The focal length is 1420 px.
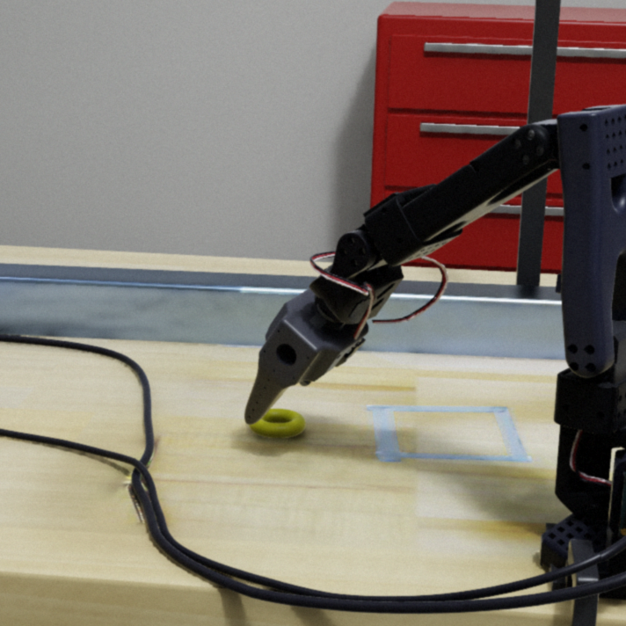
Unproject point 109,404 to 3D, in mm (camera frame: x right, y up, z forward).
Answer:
(-149, -67, 1031)

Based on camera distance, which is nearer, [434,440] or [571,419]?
[571,419]

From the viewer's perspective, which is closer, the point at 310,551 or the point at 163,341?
the point at 310,551

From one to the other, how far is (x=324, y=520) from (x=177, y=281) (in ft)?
1.260

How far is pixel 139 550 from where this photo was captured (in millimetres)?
798

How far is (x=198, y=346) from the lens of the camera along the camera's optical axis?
117.4cm

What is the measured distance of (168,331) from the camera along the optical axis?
3.867ft

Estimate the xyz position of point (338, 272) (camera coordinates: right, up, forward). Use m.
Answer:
(0.015, 0.025, 0.862)

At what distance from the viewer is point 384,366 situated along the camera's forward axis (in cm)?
113.8

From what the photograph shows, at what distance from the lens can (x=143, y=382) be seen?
3.492ft

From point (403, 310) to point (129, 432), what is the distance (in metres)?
0.284

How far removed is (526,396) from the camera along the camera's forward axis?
1.076 m

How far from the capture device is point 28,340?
3.817 ft

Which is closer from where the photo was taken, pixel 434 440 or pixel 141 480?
pixel 141 480

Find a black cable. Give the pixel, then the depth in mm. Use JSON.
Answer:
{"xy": [602, 585], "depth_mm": 664}

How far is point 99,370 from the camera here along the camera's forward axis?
3.631 ft

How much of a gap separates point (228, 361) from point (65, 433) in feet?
0.655

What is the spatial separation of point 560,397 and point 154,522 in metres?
0.244
